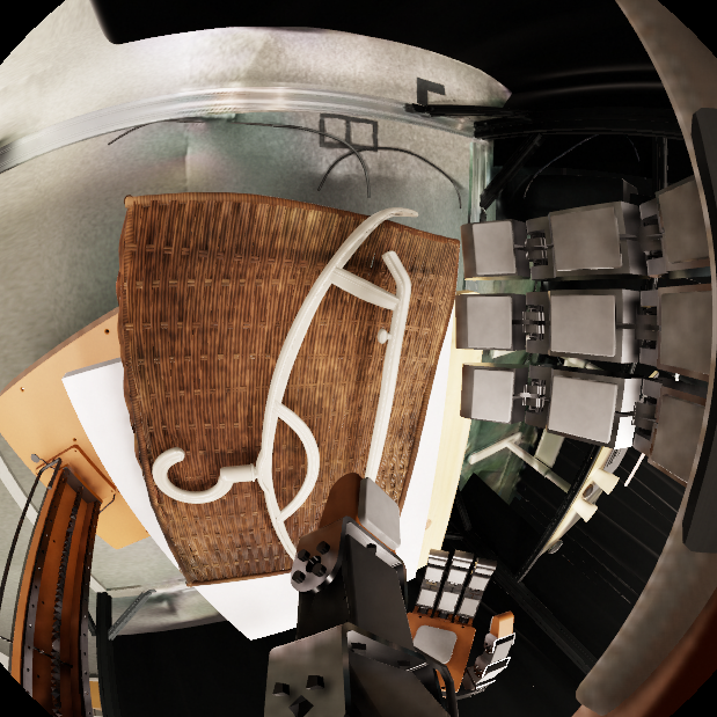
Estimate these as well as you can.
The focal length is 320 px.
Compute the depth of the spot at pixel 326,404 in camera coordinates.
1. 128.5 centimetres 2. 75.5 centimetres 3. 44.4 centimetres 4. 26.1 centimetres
4
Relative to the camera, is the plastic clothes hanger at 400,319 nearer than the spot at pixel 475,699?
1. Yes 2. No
1
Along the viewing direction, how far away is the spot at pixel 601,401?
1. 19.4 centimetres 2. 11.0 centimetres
2
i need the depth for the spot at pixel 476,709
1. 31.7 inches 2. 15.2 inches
1
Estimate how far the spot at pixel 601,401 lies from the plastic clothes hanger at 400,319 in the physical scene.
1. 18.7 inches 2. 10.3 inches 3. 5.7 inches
3
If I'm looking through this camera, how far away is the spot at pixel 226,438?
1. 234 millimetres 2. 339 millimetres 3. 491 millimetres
1
